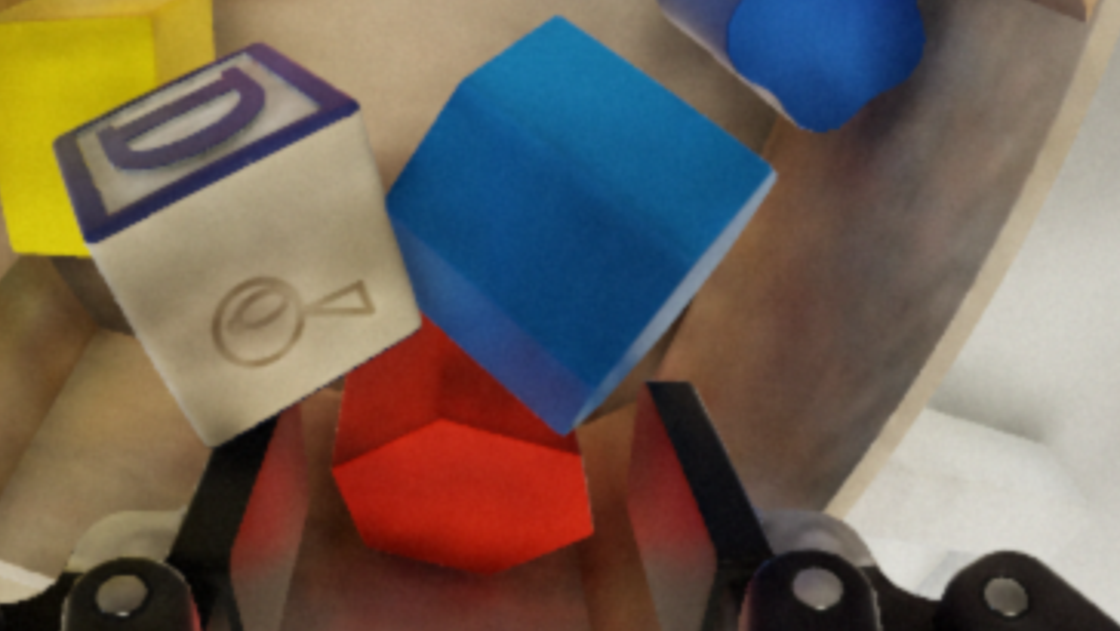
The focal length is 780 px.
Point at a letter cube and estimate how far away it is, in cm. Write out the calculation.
Location: (269, 306)
Edges: (117, 302), (378, 171)
Size in the image = sqrt((378 - 117)^2 + (302 - 171)^2) = 292 px
True size ≈ 2.9 cm
Depth = focal length * true size / size in the image = 780 * 2.9 / 292 = 7.7 cm
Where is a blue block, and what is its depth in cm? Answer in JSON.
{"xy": [567, 297], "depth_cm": 7.2}
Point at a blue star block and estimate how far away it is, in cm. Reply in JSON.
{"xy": [832, 32], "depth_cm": 8.5}
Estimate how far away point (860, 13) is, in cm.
8.4
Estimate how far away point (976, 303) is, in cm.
7.2
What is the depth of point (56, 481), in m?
0.106
